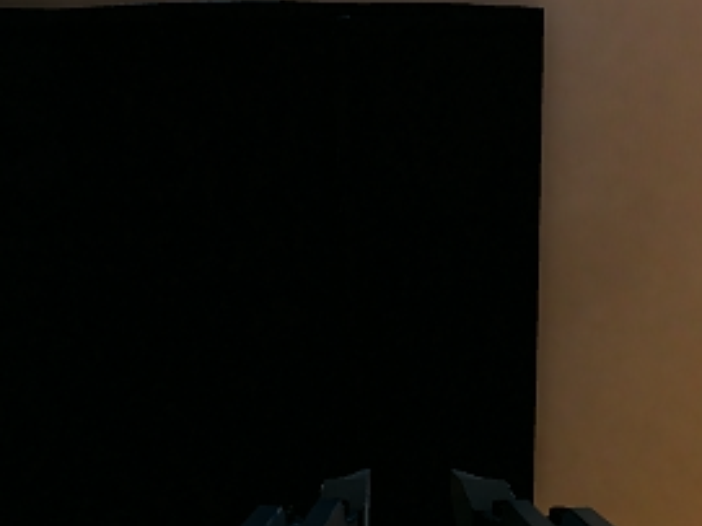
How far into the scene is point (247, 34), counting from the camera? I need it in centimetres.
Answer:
20.8
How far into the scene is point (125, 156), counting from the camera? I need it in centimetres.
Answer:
20.5
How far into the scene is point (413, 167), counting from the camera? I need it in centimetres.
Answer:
23.0
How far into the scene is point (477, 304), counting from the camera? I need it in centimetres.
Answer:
25.2
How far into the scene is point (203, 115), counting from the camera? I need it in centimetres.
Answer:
21.0
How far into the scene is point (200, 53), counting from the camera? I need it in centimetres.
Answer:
20.5
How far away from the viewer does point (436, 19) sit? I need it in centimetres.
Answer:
22.4
